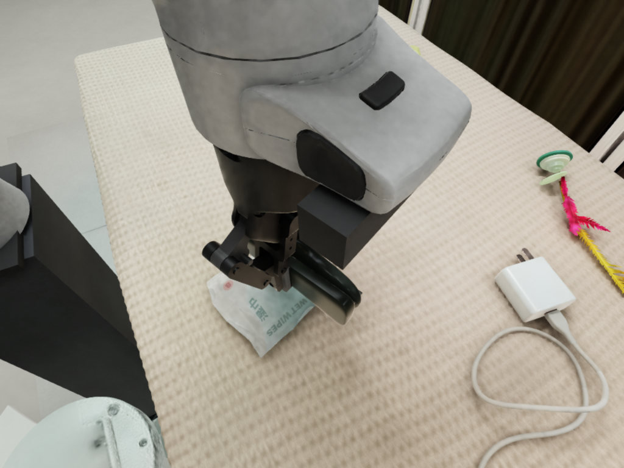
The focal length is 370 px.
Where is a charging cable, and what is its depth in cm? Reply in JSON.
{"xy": [474, 369], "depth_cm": 33.4}
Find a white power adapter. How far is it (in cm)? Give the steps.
Pixel: (531, 292)
Endpoints: (511, 304), (553, 270)
Apparent size = √((553 - 511)² + (304 - 270)²) = 54 px
True size ≈ 5.5 cm
Depth = focal length · true size / apparent size = 370 · 5.5 / 54 = 37.7 cm
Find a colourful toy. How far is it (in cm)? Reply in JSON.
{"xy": [556, 177], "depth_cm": 46.0}
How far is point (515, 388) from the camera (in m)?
0.33
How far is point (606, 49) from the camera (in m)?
0.64
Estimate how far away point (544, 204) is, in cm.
46.0
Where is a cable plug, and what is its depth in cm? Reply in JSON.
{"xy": [563, 328], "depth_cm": 34.8}
